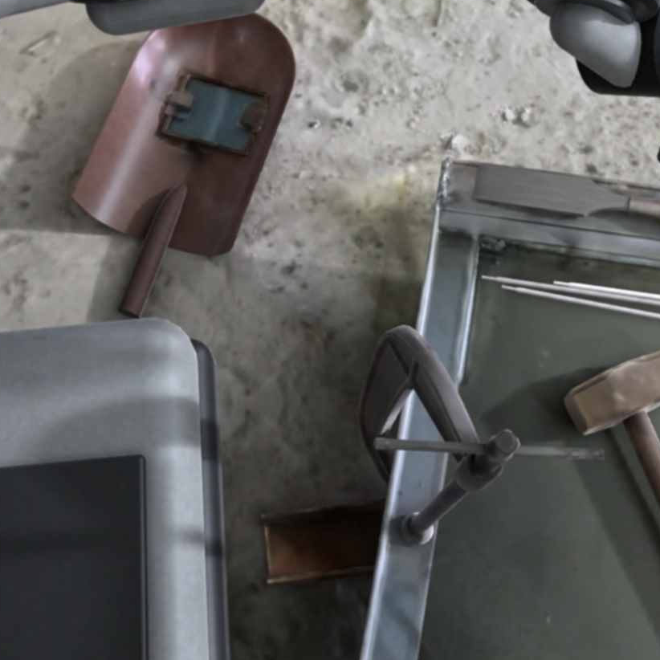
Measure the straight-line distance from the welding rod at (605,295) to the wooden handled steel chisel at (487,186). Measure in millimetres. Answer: Roughly 151 millimeters.
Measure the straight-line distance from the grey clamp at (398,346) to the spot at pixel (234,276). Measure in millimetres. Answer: Roughly 428 millimeters.
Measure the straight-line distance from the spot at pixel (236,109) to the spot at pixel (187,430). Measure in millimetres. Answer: Roughly 485 millimeters.
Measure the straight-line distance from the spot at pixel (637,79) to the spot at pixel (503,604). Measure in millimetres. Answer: Roughly 502 millimeters.
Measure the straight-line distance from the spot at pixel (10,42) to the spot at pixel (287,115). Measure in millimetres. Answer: Roughly 378 millimeters.
